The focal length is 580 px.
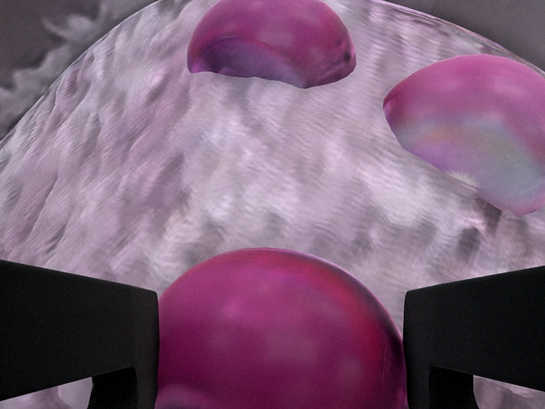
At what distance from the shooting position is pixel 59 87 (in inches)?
8.32

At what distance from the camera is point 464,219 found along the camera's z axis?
136mm

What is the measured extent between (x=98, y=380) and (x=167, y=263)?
0.139 ft

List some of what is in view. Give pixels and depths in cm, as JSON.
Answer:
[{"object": "onion", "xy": [502, 139], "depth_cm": 13.3}]

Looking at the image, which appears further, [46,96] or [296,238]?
[46,96]

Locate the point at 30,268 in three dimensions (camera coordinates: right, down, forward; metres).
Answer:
(-0.019, 0.005, 0.045)

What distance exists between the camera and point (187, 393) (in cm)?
8.3

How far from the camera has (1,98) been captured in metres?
0.22

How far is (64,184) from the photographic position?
15.3 centimetres

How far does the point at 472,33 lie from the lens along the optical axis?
206 millimetres

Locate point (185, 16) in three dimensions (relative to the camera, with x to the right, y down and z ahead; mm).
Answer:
(-30, -66, 202)

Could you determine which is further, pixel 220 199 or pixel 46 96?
pixel 46 96

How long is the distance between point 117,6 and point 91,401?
183mm

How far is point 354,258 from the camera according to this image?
0.397 ft

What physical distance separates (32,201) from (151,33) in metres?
0.08

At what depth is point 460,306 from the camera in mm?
62

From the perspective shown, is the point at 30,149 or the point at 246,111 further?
the point at 30,149

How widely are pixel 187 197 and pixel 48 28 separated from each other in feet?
0.42
